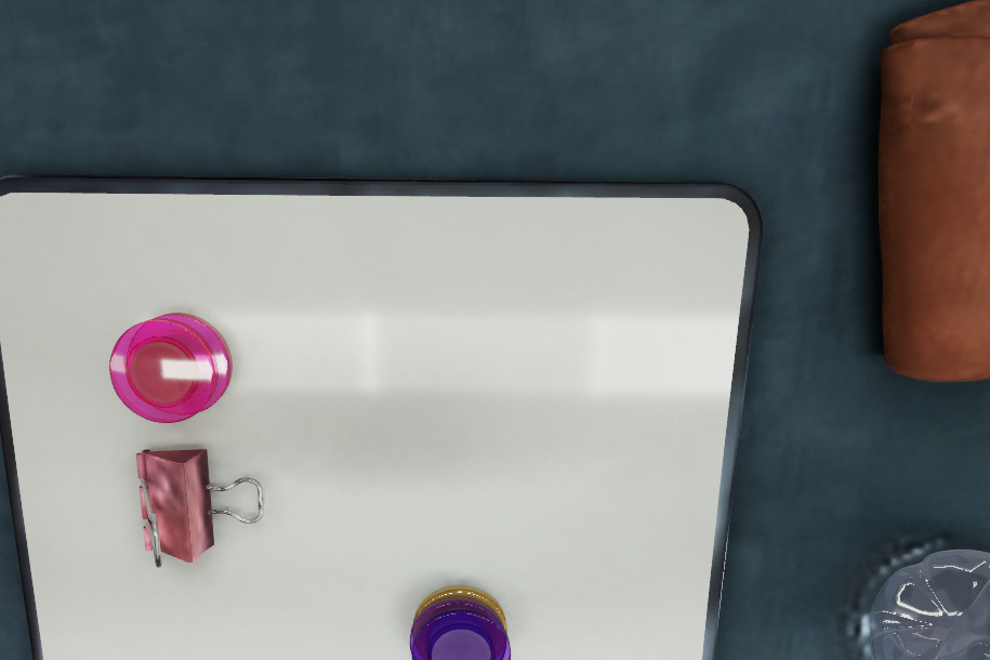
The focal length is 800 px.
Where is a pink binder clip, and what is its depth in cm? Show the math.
Pixel: (167, 500)
Endpoints: (141, 509), (262, 497)
Size in the image = √((262 − 141)² + (509 − 497)²) = 122 px
Real size ≈ 3.7 cm
Depth = focal length × real size / size in the image = 800 × 3.7 / 122 = 24.3 cm
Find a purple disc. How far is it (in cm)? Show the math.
Pixel: (469, 649)
Endpoints: (411, 651), (510, 651)
Size in the image = 510 − 411 = 99 px
Real size ≈ 3.0 cm
Depth = focal length × real size / size in the image = 800 × 3.0 / 99 = 24.2 cm
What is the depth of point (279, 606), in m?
0.262
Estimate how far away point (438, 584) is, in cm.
25.9
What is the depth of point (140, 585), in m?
0.261
